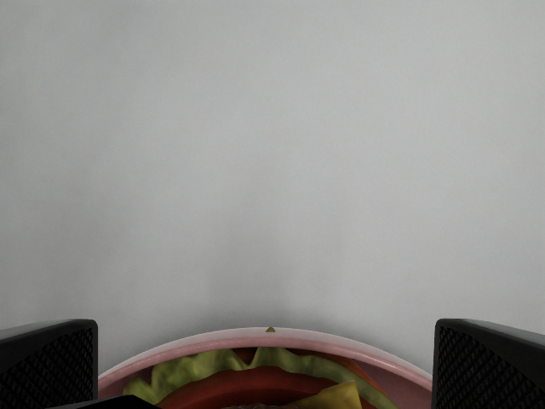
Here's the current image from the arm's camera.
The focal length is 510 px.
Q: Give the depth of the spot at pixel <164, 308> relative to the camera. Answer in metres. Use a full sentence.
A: The depth at the spot at pixel <164, 308> is 0.191 m.
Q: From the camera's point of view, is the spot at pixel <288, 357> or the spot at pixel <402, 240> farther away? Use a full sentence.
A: Measured from the camera, the farther of the spot at pixel <402, 240> and the spot at pixel <288, 357> is the spot at pixel <402, 240>.
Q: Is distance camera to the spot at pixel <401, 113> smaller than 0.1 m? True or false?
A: false
